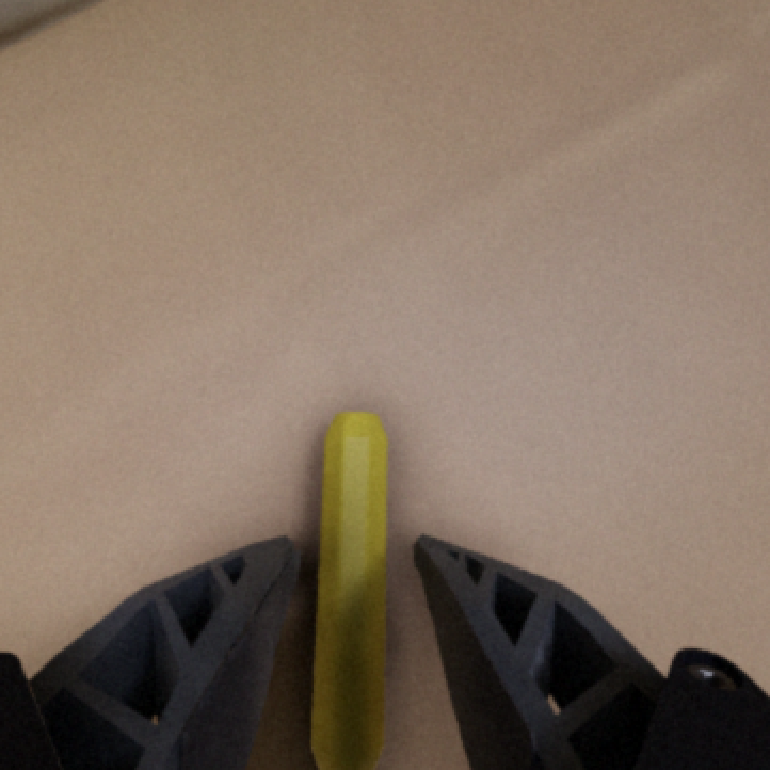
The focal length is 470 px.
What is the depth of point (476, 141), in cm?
17.1
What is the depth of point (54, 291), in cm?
14.9
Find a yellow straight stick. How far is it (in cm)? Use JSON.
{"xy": [338, 640], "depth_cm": 11.2}
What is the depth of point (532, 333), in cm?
15.3
